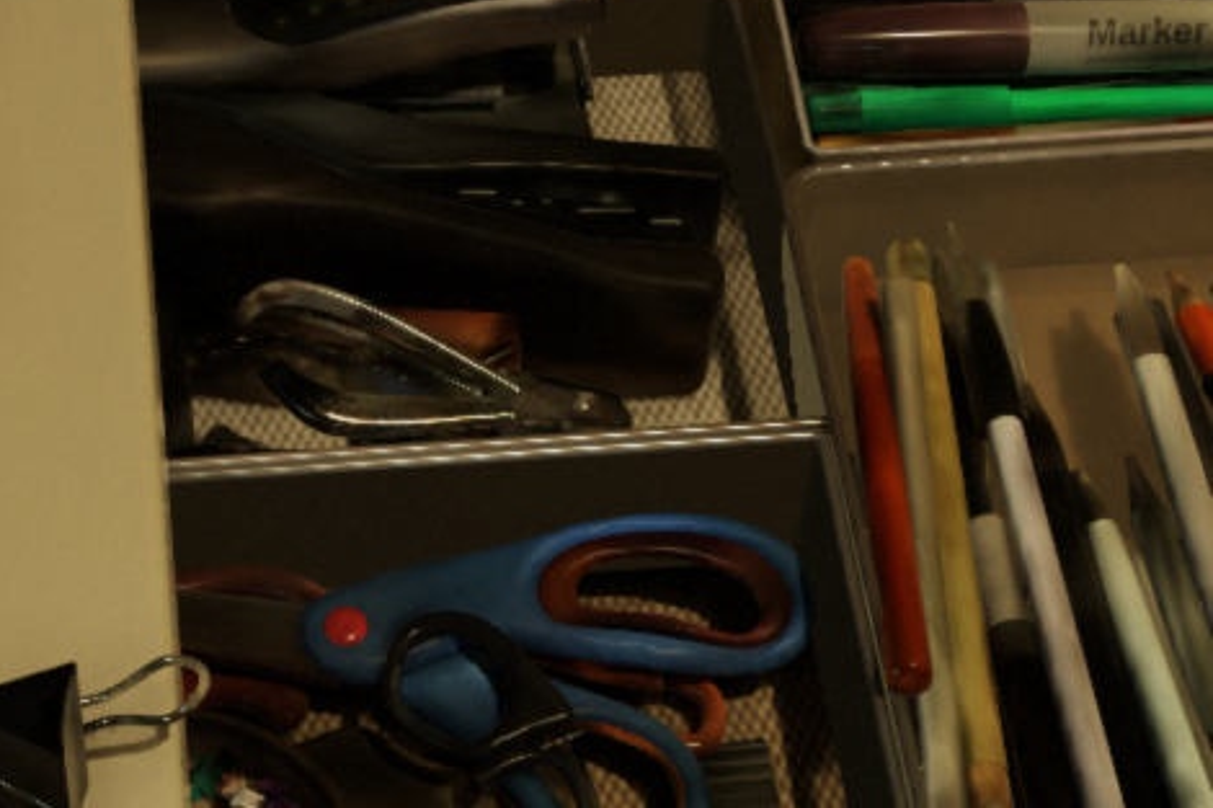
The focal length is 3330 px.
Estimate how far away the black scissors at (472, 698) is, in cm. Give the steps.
Physical size ≈ 3.7 cm
Opposite edges: (402, 628), (519, 745)
Apparent size = sqrt((519 - 402)^2 + (745 - 628)^2) = 165 px
Distance from the camera = focal length * physical size / apparent size = 3330 * 3.7 / 165 = 74.7 cm
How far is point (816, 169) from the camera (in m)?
0.773
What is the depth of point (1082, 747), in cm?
68.5
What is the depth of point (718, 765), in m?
0.719
